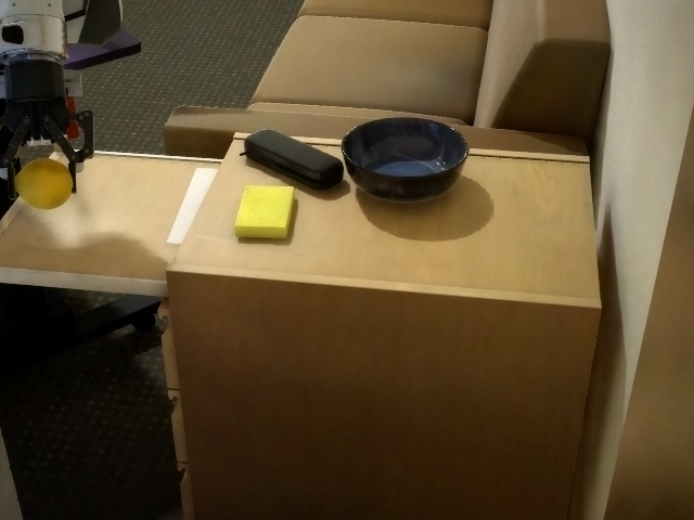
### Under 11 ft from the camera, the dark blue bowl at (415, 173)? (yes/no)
Yes.

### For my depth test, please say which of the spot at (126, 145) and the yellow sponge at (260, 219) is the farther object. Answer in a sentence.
The spot at (126, 145) lies farther out.

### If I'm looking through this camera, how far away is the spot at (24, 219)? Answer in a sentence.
I'd say 5.2 ft.

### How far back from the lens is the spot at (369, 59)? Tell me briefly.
8.7 ft.

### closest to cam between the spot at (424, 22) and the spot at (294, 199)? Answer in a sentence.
The spot at (294, 199) is closer to the camera.

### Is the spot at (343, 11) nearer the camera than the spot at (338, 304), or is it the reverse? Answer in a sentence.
The spot at (338, 304) is in front.

